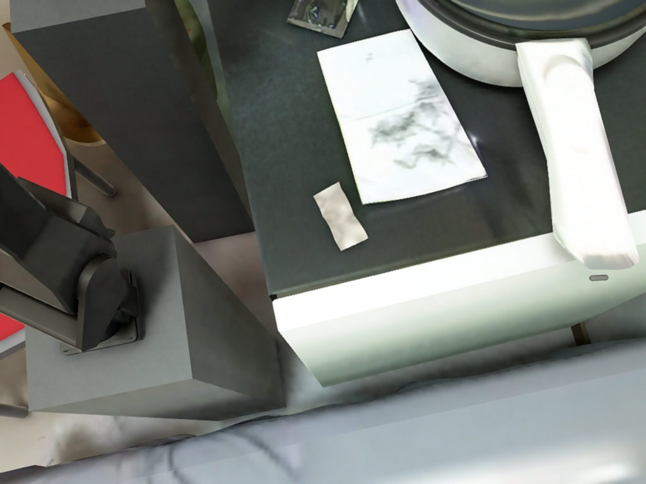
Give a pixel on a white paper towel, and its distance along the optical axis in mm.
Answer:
(420,157), 557 mm

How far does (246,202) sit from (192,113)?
0.416m

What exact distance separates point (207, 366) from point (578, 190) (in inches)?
14.29

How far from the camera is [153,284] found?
54.1cm

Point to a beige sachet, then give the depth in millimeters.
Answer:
(336, 198), 547 millimeters

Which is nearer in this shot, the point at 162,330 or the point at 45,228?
the point at 45,228

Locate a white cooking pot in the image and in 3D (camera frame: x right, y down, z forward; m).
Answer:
(593, 227), at (0.183, -0.010, 0.412)

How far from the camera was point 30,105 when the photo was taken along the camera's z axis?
952mm

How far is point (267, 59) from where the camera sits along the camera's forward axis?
1.967 feet

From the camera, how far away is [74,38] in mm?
650

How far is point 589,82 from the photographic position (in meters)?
0.446

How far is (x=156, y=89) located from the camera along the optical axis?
0.768 m

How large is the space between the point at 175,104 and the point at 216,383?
38.9 centimetres

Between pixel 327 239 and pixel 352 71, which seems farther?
pixel 352 71

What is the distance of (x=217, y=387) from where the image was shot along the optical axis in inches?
24.62

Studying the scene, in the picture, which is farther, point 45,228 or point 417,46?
point 417,46

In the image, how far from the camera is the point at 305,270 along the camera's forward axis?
0.535 meters

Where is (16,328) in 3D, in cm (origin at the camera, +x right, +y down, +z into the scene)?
(-42.6, 12.0, 85.1)

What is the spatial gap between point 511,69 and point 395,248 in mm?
175

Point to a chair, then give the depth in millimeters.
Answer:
(38, 99), 961 millimeters

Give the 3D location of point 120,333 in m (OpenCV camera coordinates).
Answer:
(-0.169, 0.076, 0.509)
